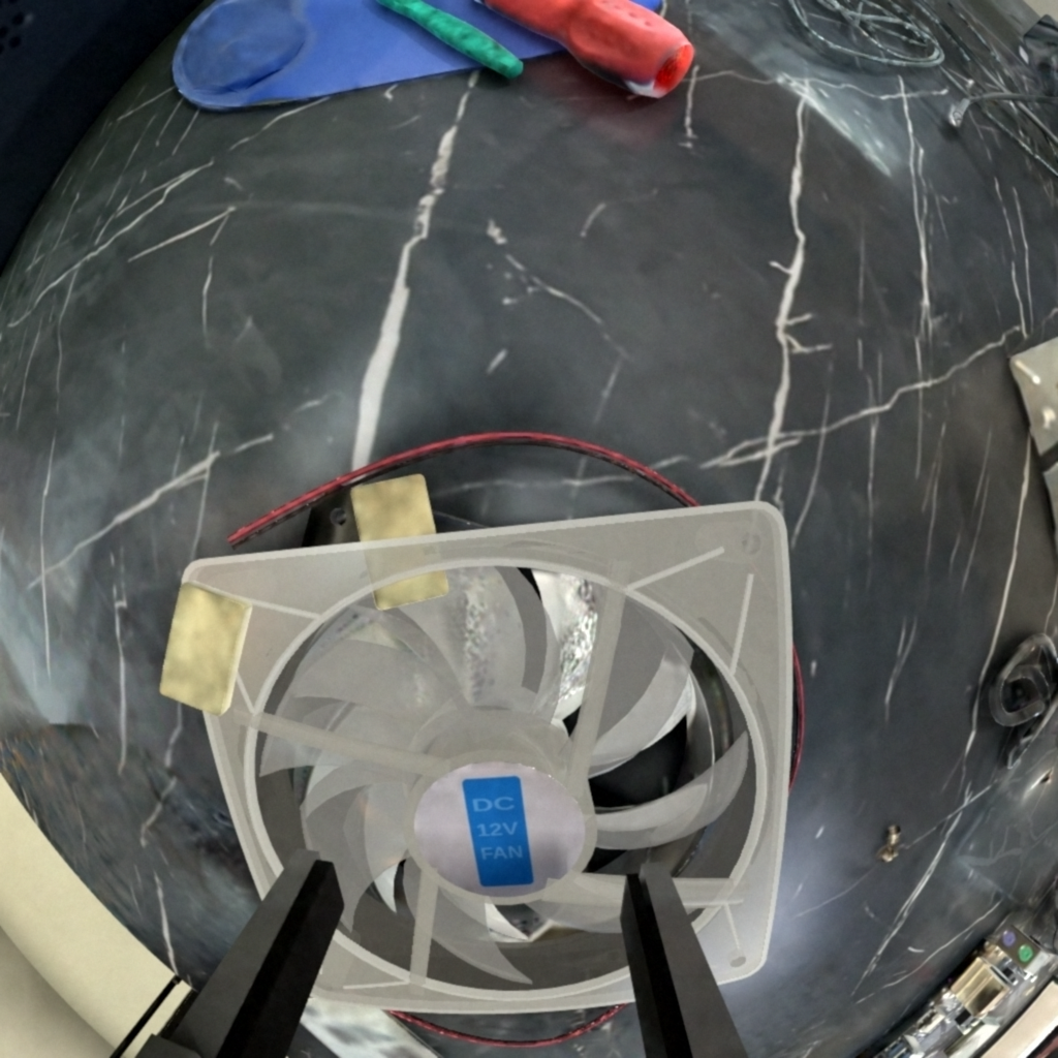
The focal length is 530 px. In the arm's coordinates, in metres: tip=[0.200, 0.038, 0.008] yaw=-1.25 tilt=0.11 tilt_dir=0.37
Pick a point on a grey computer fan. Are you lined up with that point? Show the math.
Grey computer fan: at (447, 735)
Spot straight below the gripper: (485, 843)
Error right in the image: about -0.009 m
Error up in the image: about 0.019 m
Image right, in the arm's axes = (cos(yaw), sin(yaw)) = (cos(-1.25), sin(-1.25)) = (0.315, -0.949)
Image up, in the arm's axes = (-sin(yaw), cos(yaw)) = (0.949, 0.315)
Move = error right * image right + error up * image up = -0.009 * (0.315, -0.949) + 0.019 * (0.949, 0.315) = (0.015, 0.015) m
Goal = tip + move = (0.200, 0.038) + (0.015, 0.015) = (0.215, 0.053) m
Distance to move = sqrt(0.015^2 + 0.015^2) = 0.021 m
Lined up (within 0.02 m)? 0.021 >= 0.02, so no
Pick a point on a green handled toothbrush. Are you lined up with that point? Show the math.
Green handled toothbrush: at (483, 50)
Spot straight below the gripper: (485, 843)
Error right in the image: about -0.008 m
Error up in the image: about 0.230 m
Image right, in the arm's axes = (cos(yaw), sin(yaw)) = (cos(-1.25), sin(-1.25)) = (0.315, -0.949)
Image up, in the arm's axes = (-sin(yaw), cos(yaw)) = (0.949, 0.315)
Move = error right * image right + error up * image up = -0.008 * (0.315, -0.949) + 0.230 * (0.949, 0.315) = (0.216, 0.080) m
Goal = tip + move = (0.200, 0.038) + (0.216, 0.080) = (0.416, 0.118) m
Distance to move = sqrt(0.216^2 + 0.080^2) = 0.230 m
Lined up (within 0.02 m)? 0.230 >= 0.02, so no
